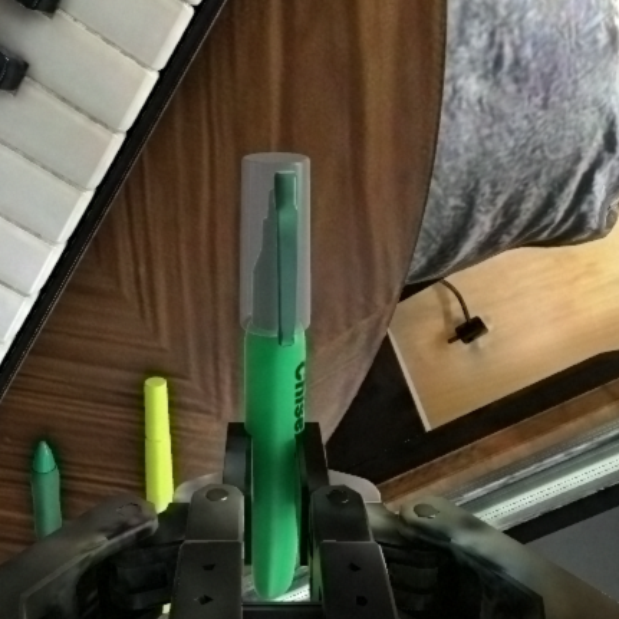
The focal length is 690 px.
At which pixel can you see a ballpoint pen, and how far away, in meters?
(40, 471), 0.263 meters

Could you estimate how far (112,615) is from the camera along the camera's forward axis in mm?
143

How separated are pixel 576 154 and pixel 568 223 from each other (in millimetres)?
88

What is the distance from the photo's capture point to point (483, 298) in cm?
130.2

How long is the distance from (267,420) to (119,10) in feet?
0.363

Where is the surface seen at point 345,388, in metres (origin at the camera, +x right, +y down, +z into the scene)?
(0.014, 0.031, 0.269)

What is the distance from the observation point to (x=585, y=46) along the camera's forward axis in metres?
0.698

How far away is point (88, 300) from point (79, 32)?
0.101 metres

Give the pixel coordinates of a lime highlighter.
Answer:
[157, 401]

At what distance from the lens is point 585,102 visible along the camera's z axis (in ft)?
2.395

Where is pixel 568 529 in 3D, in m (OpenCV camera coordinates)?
(0.183, 0.157, 0.496)

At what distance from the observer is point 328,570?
0.120m

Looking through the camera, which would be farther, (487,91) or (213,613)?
(487,91)

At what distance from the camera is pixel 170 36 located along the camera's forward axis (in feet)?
0.584

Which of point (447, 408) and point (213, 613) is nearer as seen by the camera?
point (213, 613)

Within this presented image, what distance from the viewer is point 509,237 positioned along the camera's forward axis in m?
0.802

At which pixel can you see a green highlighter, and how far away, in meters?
(286, 305), 0.165 meters

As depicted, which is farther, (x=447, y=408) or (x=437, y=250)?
(x=447, y=408)

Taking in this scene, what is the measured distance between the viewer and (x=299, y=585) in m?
0.531

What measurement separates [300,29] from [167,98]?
53mm
